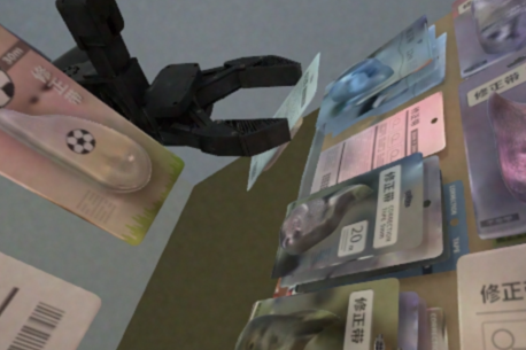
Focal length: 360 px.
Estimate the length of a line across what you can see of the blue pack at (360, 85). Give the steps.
Real span ≈ 15.9 cm
Edges: (318, 115), (429, 36)
Apparent span = √((429 − 318)² + (115 − 36)²) = 136 px
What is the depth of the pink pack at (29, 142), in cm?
24.2
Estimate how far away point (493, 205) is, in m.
0.203
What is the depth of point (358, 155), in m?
0.395
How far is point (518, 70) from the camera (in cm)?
24.8
